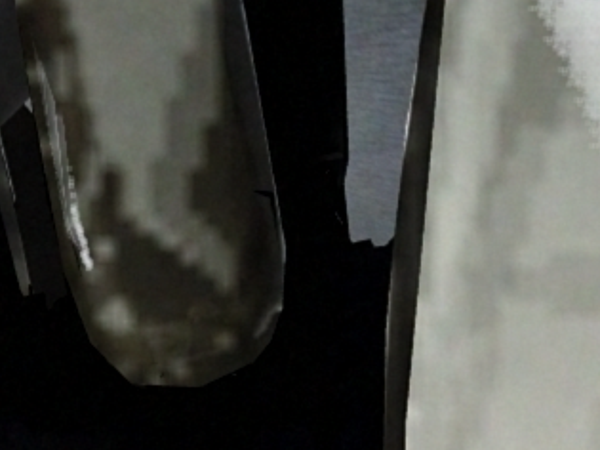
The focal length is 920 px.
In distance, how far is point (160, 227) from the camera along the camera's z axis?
6.3 centimetres

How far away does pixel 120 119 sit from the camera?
0.212 feet

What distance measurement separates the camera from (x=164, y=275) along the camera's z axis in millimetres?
63

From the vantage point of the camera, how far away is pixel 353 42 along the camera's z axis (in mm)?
222

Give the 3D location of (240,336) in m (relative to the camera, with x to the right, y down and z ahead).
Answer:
(-0.004, 0.008, 0.064)

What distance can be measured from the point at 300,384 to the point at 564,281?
0.06 m

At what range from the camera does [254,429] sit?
90 mm

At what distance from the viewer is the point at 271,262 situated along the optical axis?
65 mm

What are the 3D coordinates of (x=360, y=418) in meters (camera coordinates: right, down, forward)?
(0.006, 0.019, 0.091)

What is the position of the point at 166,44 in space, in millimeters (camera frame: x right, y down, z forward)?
(-9, -13, 67)

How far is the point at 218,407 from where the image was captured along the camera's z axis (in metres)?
0.09

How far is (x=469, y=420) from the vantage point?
41mm

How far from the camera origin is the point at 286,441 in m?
0.09
